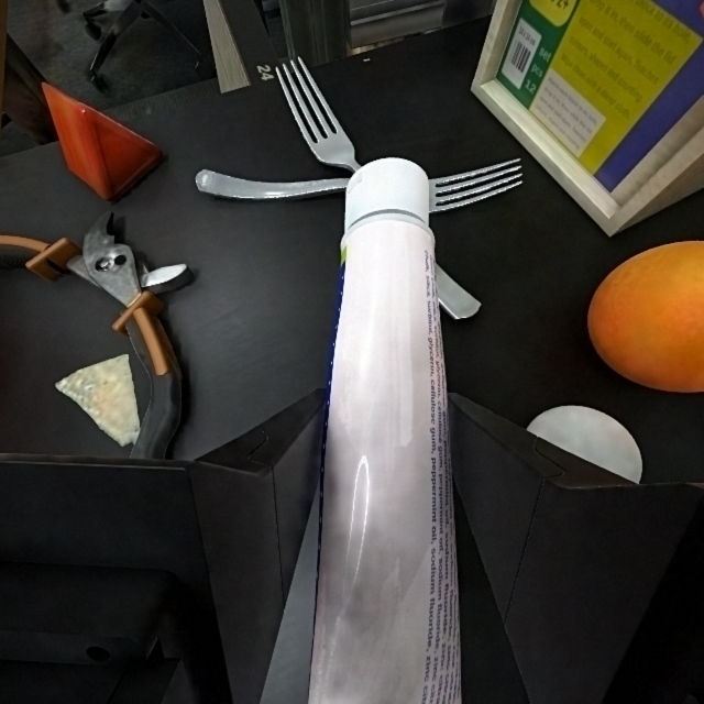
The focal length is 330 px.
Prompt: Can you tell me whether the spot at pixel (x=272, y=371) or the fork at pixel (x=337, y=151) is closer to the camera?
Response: The spot at pixel (x=272, y=371).

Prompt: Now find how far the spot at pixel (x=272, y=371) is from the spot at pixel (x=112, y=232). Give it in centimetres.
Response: Around 13.1 centimeters.

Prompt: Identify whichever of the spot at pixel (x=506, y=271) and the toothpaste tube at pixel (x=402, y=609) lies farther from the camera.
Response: The spot at pixel (x=506, y=271).

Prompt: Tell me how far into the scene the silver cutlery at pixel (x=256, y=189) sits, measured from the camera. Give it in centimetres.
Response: Around 20.3 centimeters.

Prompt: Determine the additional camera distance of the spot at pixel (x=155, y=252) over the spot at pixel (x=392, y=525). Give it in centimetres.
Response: Around 12.0 centimeters.

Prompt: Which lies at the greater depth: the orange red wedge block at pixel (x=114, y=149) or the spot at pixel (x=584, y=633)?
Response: The orange red wedge block at pixel (x=114, y=149).

